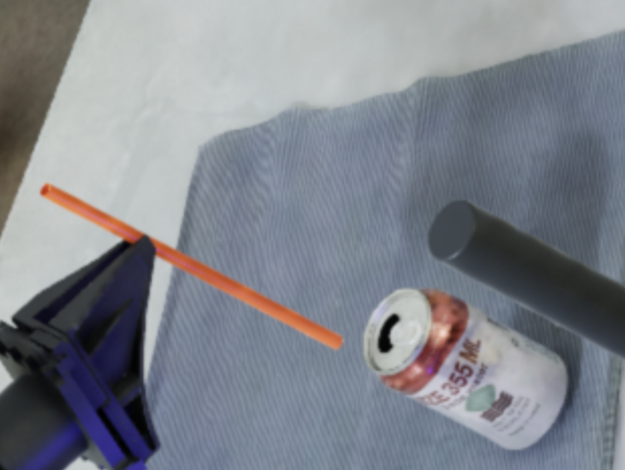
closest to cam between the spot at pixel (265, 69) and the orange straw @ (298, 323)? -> The orange straw @ (298, 323).
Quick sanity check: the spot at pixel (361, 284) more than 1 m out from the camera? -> Yes.
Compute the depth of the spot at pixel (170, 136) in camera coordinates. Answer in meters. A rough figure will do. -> 3.1 m.
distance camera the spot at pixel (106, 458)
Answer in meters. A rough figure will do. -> 2.5 m.
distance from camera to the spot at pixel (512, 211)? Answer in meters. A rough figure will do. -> 2.8 m.
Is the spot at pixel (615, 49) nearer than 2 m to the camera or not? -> No.
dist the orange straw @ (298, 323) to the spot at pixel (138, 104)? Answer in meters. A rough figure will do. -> 0.6 m.
